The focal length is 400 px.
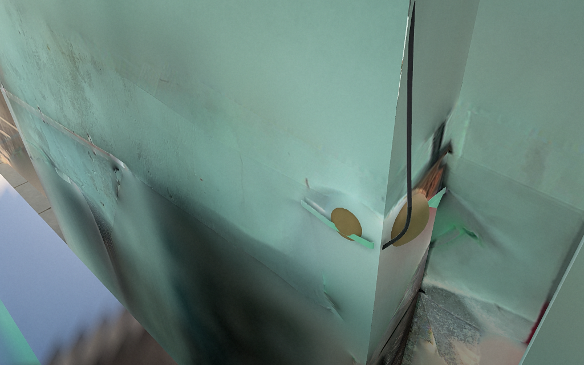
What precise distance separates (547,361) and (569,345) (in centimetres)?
3.9

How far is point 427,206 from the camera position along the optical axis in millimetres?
575

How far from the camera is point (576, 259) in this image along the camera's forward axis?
0.360 m

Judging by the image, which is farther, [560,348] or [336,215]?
[336,215]

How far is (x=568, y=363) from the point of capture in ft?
1.349

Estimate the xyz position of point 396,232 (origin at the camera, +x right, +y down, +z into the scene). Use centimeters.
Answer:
(14.2, 6.9, 54.2)

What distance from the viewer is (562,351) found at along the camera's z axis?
41.1 cm

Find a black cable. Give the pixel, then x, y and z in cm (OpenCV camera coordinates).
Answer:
(408,224), at (14.3, 5.2, 49.0)

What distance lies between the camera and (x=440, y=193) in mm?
621

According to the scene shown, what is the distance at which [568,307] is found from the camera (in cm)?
38.5

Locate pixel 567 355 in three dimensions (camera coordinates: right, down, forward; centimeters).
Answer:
(28.3, 17.8, 40.9)

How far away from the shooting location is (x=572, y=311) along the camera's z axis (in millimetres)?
384

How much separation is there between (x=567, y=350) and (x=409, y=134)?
272mm

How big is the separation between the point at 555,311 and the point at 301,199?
33.5 centimetres

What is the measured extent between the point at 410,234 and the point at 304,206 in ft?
0.514

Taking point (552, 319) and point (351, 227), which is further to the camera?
point (351, 227)

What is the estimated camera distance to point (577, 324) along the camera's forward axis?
15.22 inches

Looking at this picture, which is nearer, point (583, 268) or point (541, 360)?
point (583, 268)
